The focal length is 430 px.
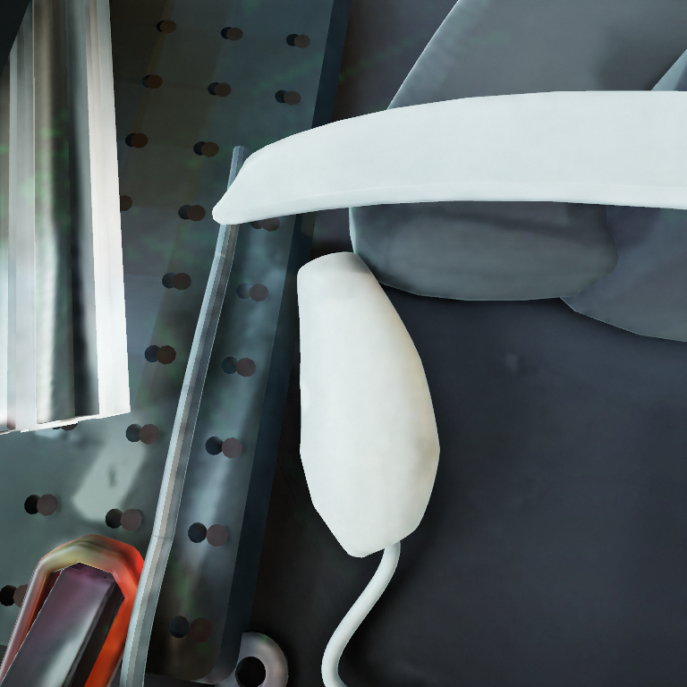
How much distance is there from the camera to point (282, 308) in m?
0.139

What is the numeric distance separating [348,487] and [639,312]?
0.323ft

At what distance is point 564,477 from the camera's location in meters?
0.136

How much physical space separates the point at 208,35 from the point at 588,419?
0.194 meters

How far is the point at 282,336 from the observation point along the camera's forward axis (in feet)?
0.458

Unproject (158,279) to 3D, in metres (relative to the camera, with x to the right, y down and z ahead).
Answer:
(-0.061, -0.021, 0.141)

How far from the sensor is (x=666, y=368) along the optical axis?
5.60 inches

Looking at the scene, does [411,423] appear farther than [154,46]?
No

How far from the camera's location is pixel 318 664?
126mm

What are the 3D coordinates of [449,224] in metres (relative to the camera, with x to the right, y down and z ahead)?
(0.027, -0.030, 0.107)

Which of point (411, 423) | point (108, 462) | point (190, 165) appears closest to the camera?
point (411, 423)

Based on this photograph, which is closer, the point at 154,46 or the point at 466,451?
the point at 466,451

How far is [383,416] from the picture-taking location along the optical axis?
0.352 ft

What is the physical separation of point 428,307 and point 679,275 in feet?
0.227

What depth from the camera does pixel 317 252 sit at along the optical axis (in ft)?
0.504

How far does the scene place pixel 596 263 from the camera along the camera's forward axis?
11.1cm

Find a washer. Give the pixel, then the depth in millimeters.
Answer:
(270, 659), 125 millimeters

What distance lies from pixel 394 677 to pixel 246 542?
0.059 meters
